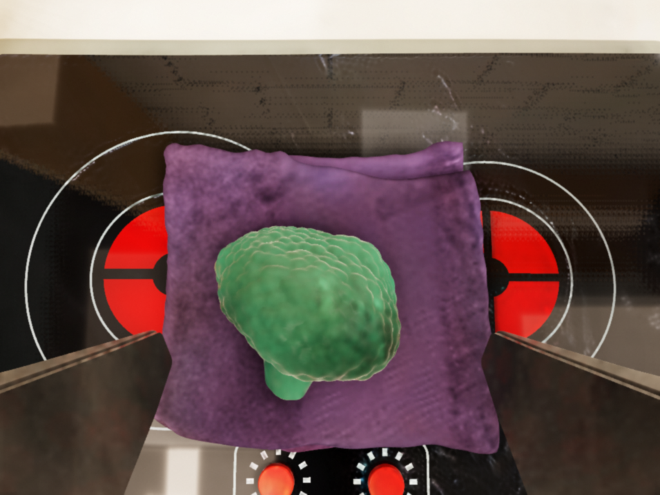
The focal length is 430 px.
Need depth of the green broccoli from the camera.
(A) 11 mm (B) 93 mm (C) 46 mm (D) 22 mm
B
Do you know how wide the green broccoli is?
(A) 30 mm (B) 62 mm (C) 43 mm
C
